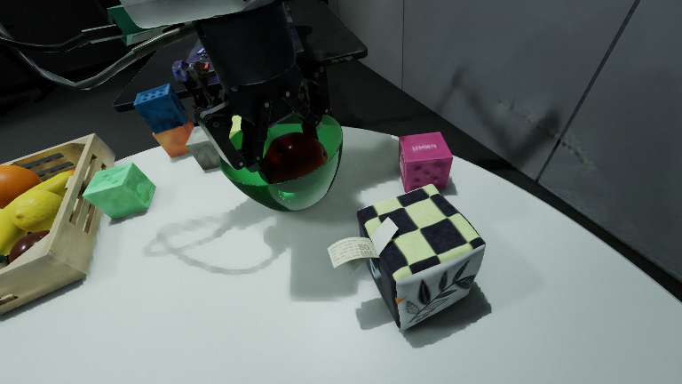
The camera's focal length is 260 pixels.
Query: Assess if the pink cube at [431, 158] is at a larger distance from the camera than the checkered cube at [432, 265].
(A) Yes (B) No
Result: A
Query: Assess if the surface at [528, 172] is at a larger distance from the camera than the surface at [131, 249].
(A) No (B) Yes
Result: B
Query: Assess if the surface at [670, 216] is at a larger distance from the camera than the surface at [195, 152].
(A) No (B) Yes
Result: B
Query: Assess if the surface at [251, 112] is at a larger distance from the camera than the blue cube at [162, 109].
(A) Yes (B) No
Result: B
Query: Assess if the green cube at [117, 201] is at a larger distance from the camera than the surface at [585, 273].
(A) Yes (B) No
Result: A
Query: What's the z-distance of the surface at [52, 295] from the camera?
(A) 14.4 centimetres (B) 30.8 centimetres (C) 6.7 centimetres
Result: B
